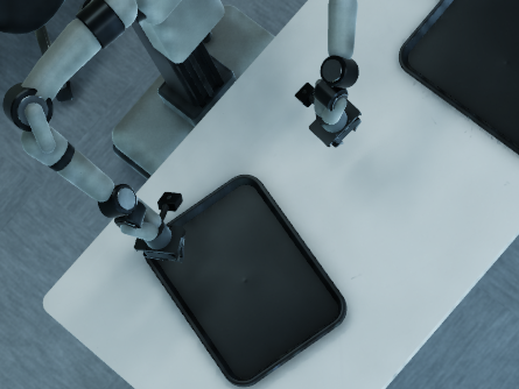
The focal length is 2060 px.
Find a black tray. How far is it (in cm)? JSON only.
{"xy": [260, 292], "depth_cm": 448.6}
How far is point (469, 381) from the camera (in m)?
5.119
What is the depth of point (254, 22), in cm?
526.4
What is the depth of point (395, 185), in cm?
451.1
